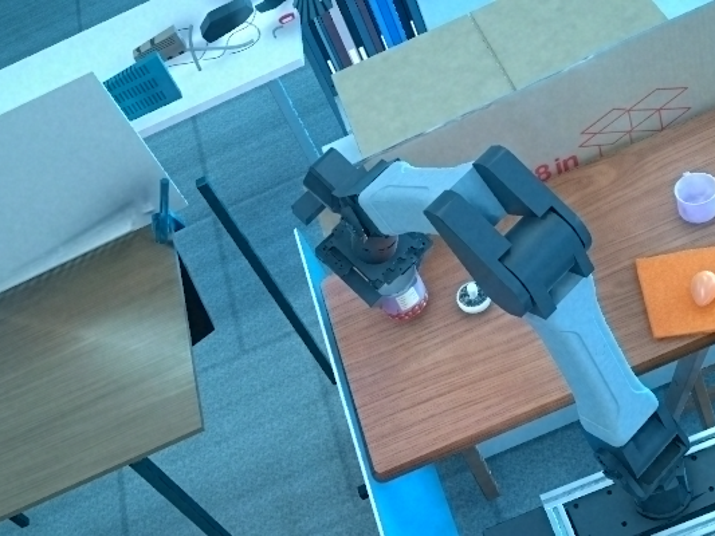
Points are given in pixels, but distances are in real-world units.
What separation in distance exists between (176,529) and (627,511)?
4.091 feet

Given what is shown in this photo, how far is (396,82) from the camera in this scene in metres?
1.581

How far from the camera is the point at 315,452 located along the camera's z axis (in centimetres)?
208.1

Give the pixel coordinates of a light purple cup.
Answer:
(696,200)

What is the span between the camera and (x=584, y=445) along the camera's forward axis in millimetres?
1884

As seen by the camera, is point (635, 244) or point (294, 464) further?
point (294, 464)

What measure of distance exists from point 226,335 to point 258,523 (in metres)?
0.510

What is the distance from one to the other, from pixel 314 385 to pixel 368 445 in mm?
979

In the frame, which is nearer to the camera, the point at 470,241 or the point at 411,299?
the point at 470,241

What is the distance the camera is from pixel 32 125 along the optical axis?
1.456 m

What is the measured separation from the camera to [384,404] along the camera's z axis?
1246mm

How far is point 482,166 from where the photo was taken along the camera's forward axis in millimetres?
859

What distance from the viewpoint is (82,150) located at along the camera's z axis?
1.509 metres

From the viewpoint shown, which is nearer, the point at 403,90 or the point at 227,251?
the point at 403,90

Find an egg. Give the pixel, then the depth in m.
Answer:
[708,282], 1.150 m

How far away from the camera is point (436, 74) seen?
1.559m

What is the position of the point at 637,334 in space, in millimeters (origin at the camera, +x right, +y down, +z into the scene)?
(337, 80, 1183)

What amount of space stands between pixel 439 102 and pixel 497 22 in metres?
0.187

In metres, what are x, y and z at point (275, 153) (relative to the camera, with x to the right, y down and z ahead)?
(-0.224, -0.314, 2.714)
